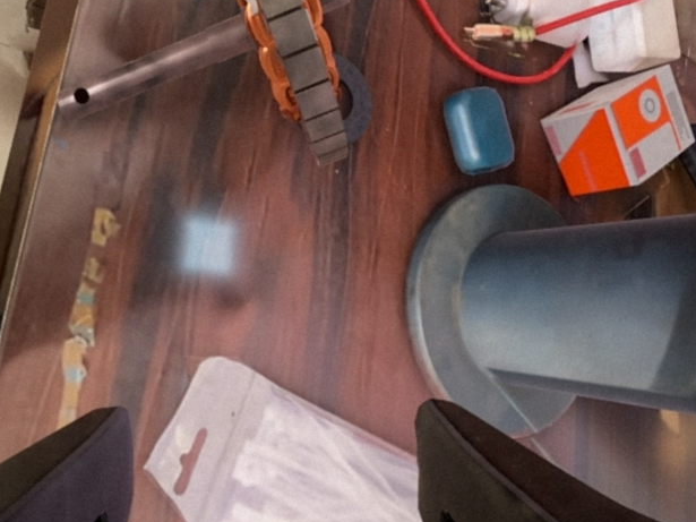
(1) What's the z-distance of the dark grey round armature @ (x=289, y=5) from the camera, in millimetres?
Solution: roughly 177 millimetres
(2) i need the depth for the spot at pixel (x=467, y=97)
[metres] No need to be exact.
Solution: roughly 0.35 metres
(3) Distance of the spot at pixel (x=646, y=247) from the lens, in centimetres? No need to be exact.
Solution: roughly 27 centimetres
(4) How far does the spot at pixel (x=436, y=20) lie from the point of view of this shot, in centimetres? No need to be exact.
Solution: roughly 36 centimetres
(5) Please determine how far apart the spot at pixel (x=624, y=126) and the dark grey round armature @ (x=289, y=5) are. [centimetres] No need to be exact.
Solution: roughly 27 centimetres
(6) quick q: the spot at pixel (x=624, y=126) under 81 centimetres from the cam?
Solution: yes
